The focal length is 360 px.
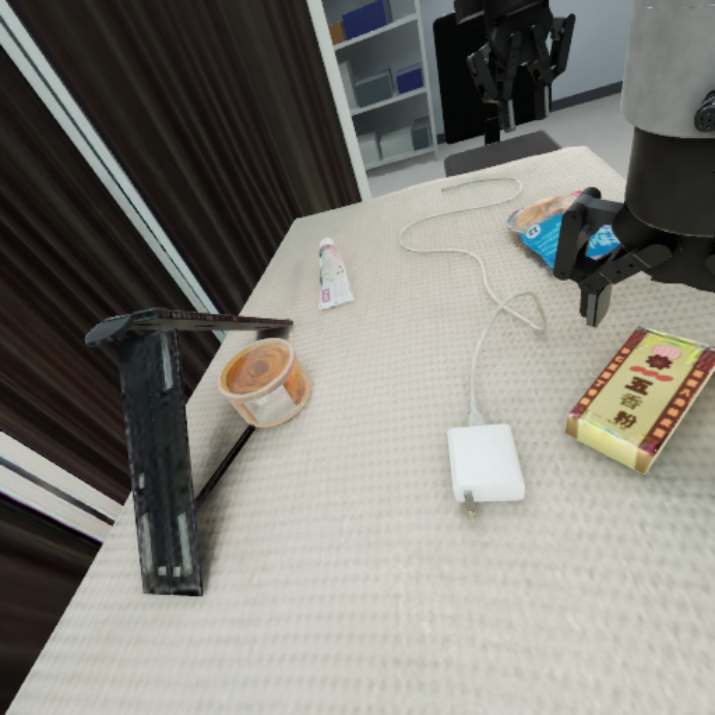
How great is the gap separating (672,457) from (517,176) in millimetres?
582

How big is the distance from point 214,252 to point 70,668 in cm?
92.9

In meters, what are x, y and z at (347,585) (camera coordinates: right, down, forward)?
(-0.008, 0.166, 0.262)

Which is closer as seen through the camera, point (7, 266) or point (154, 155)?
point (7, 266)

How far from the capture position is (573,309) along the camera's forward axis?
1.287ft

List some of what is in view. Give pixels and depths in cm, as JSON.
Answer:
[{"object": "white cable", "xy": [472, 367], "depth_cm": 32.5}, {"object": "white toothpaste tube", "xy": [337, 285], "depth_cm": 54.8}, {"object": "orange round container", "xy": [284, 397], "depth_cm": 37.6}, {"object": "white charger block", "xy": [479, 453], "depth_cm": 27.6}, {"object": "black folding stand", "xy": [168, 436], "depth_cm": 29.5}]

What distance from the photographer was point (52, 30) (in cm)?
67.8

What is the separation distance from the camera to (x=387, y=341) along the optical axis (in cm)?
44.3

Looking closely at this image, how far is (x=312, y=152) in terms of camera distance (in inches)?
42.10

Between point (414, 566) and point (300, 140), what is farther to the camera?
point (300, 140)

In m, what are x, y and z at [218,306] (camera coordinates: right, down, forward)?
(-0.417, -0.153, 1.081)

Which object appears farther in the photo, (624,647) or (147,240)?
(147,240)

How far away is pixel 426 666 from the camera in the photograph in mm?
218

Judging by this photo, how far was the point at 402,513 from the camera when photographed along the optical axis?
28.8 cm

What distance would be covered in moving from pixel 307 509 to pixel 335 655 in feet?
0.344

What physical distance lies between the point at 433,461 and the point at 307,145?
1049mm

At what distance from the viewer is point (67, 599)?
1.672 feet

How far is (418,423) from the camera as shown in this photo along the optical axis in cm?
34.4
